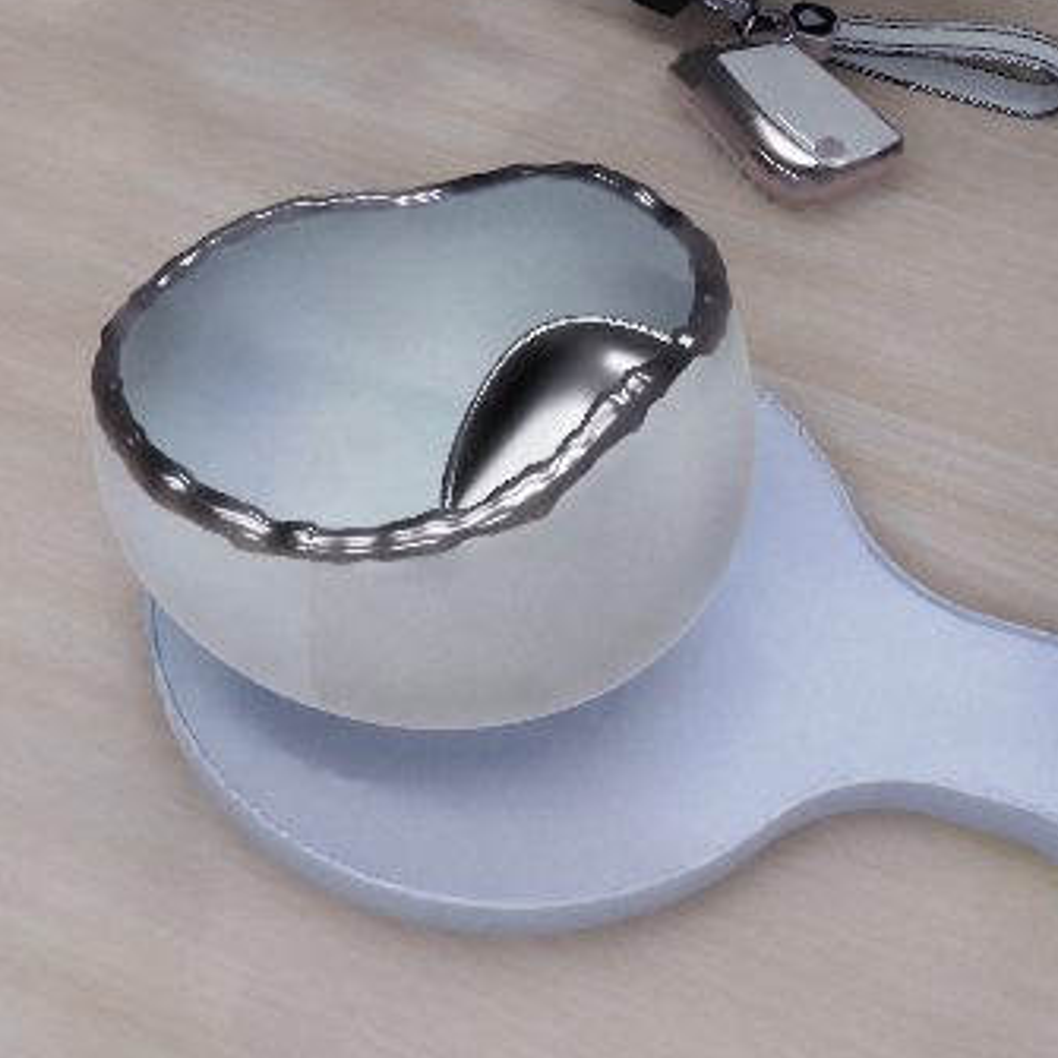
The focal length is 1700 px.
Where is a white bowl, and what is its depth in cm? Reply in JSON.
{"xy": [367, 503], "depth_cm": 39.9}
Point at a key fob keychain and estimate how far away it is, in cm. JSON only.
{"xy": [819, 115], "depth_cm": 48.7}
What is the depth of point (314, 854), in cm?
35.7
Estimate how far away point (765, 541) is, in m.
0.407
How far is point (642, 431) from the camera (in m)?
0.297
